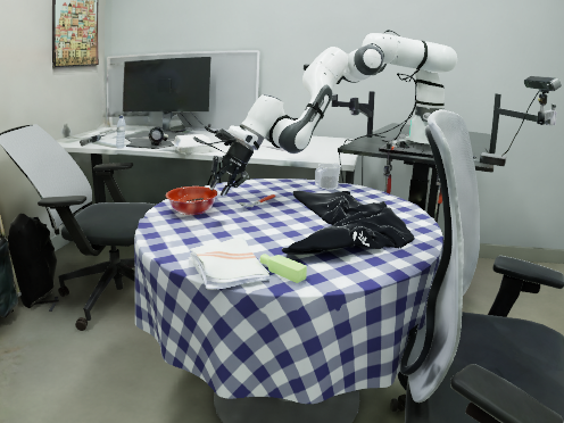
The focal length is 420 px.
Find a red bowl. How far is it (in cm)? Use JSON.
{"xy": [200, 208], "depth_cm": 123.7}
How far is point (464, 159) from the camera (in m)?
1.002
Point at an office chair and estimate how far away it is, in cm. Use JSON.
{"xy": [515, 396], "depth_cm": 61.0}
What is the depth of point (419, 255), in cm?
100.3
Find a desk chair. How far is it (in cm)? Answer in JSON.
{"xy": [68, 198], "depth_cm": 166.1}
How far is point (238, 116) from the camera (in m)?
2.742
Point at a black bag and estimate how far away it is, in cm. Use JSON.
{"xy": [35, 255], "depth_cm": 182.5}
